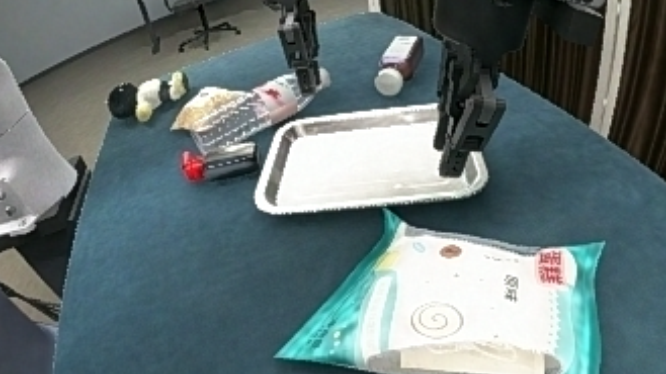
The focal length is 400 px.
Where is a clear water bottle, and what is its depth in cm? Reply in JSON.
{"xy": [274, 94], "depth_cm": 57.3}
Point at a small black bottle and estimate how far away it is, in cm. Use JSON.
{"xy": [225, 166], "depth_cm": 49.3}
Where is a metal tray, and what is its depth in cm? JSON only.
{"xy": [345, 154], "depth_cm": 51.3}
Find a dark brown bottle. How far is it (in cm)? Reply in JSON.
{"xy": [411, 47], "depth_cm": 64.9}
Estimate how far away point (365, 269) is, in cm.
34.8
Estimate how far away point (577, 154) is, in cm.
43.3
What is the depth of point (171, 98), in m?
0.764
